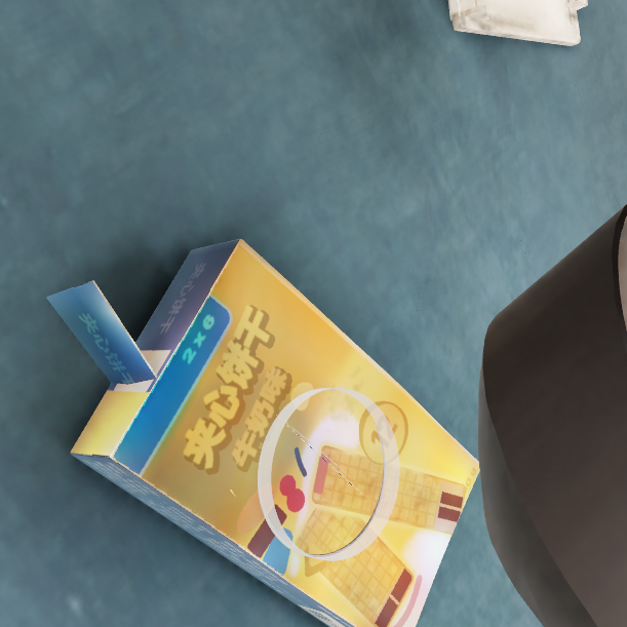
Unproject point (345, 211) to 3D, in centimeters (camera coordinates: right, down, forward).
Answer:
(1.3, -4.3, 37.4)

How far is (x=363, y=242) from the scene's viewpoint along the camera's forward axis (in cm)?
38.0

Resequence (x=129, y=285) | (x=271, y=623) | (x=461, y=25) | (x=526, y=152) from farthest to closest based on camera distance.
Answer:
(x=526, y=152) → (x=461, y=25) → (x=271, y=623) → (x=129, y=285)

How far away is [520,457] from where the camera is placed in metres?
0.13

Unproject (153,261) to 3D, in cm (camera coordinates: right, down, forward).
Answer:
(-5.7, -1.8, 31.4)

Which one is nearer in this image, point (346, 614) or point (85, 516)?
point (85, 516)

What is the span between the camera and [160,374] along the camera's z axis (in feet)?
0.92

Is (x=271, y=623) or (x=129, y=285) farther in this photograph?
(x=271, y=623)

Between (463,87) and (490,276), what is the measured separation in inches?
3.62

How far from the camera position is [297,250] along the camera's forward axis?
14.01 inches

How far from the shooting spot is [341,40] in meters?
0.38

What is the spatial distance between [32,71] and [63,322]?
8.3 cm

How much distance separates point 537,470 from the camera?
127 millimetres

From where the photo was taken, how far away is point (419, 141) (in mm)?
406

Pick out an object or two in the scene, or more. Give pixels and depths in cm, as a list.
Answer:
- yellow snack box (198, 446): 28.5 cm

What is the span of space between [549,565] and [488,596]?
31.0 cm

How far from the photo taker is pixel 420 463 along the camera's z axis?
349mm

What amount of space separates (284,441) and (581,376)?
0.625 feet
